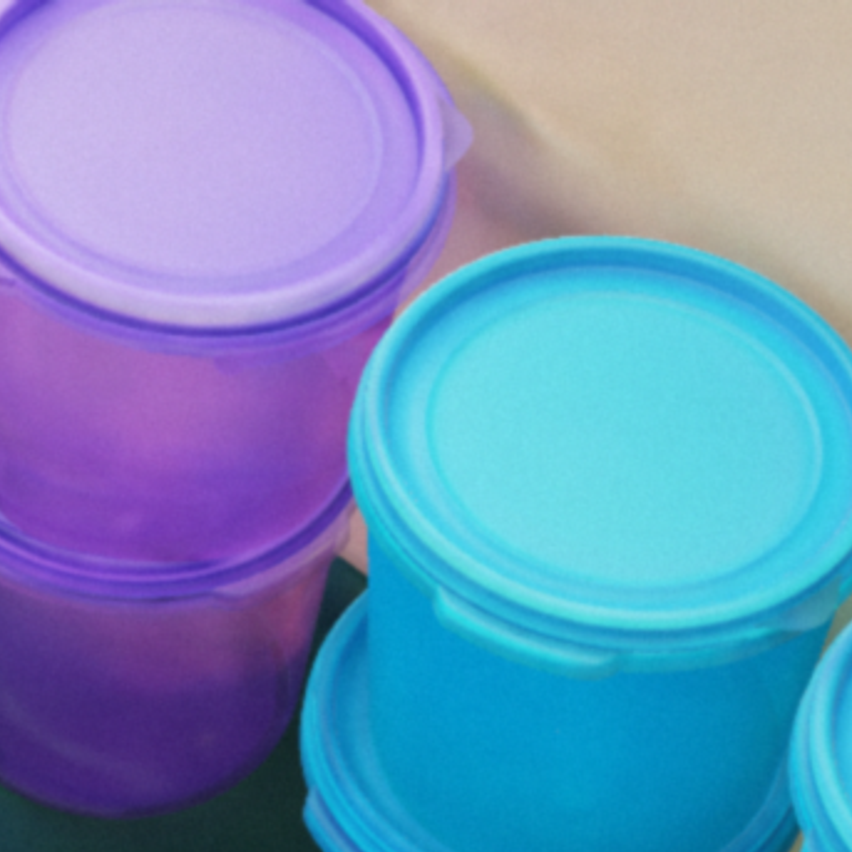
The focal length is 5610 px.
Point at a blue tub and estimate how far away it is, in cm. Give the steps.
Pixel: (575, 818)
Opposite edges: (367, 618), (769, 788)
Size in pixels = sqrt((769 - 367)^2 + (788 - 618)^2) = 436 px
Actual size: about 17.9 cm
Depth = focal length * actual size / size in pixels = 5610 * 17.9 / 436 = 230.3 cm
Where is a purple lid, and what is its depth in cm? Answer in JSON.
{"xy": [157, 232], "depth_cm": 224.5}
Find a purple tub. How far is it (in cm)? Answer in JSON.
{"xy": [100, 480], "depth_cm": 231.7}
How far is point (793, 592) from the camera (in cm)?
212.9
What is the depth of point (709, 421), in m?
2.193
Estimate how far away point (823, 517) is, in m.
2.163
